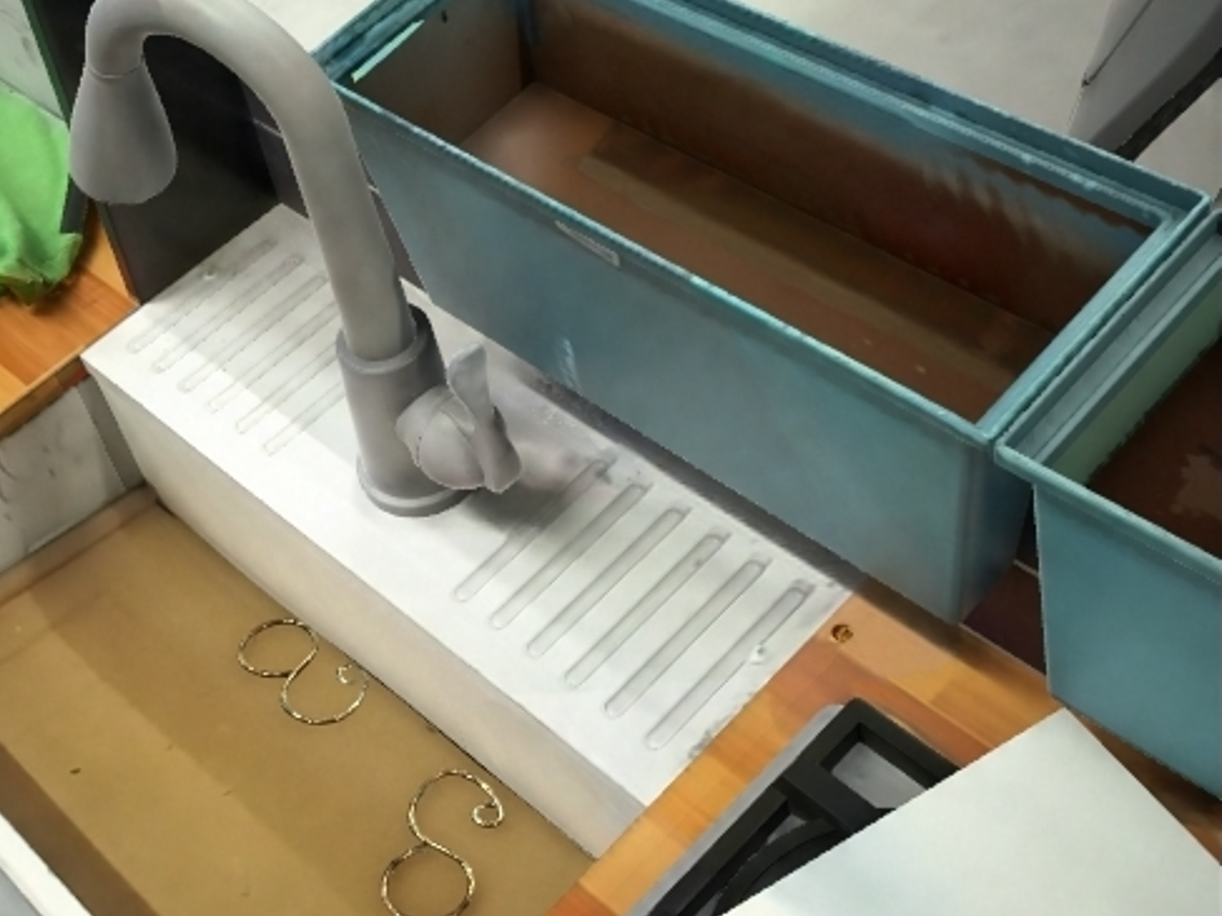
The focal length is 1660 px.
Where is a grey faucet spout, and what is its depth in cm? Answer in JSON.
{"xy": [106, 121], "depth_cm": 55.2}
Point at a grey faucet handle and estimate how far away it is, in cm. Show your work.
Pixel: (452, 442)
Opposite edges: (421, 437), (501, 411)
Size in pixels = √((501 - 421)² + (437 - 411)²) = 84 px
Physical size ≈ 2.9 cm
Depth = focal length · physical size / size in pixels = 1660 · 2.9 / 84 = 57.3 cm
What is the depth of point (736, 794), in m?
0.530
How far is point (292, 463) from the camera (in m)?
0.655
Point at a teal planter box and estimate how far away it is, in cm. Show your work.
Pixel: (706, 269)
Opposite edges: (604, 409), (815, 32)
Size in pixels = √((815 - 604)² + (409 - 32)²) = 432 px
Physical size ≈ 14.2 cm
Depth = focal length · physical size / size in pixels = 1660 · 14.2 / 432 = 54.6 cm
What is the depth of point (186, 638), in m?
0.732
